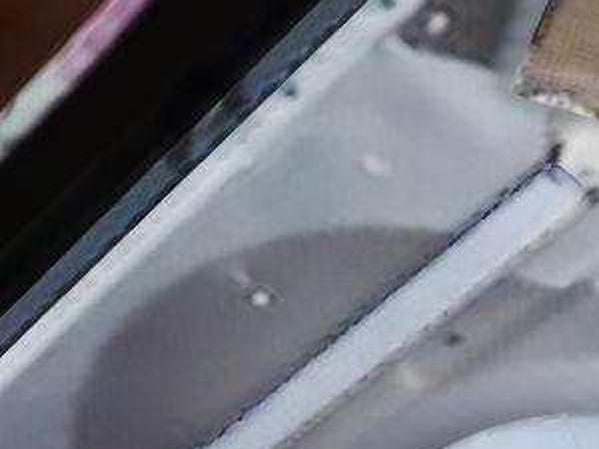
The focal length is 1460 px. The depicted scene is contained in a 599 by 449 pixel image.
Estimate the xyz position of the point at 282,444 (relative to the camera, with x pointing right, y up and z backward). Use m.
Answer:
(-0.003, -0.040, -0.261)

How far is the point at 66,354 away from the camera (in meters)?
0.249

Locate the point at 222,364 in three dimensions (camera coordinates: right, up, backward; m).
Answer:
(-0.013, -0.024, -0.250)

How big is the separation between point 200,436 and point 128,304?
0.105ft

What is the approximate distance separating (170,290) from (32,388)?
0.109 feet

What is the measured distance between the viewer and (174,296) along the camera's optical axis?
0.242 m

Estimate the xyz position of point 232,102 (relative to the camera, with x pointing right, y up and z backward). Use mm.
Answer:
(-10, 18, -218)

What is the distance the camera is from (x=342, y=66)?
217mm

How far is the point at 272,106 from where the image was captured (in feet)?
0.725

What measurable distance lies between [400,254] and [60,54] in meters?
0.062

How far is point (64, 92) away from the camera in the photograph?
0.722ft

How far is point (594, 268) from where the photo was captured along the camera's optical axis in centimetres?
23.9

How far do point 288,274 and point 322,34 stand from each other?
1.81 inches

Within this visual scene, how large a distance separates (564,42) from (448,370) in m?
0.066

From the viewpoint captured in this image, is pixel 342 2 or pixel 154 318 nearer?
pixel 342 2

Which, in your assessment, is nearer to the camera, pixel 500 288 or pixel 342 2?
pixel 342 2

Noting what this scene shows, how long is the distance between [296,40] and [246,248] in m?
0.039

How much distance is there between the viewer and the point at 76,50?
0.709 feet

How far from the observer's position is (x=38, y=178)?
0.229m

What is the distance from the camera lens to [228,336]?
24.7 cm
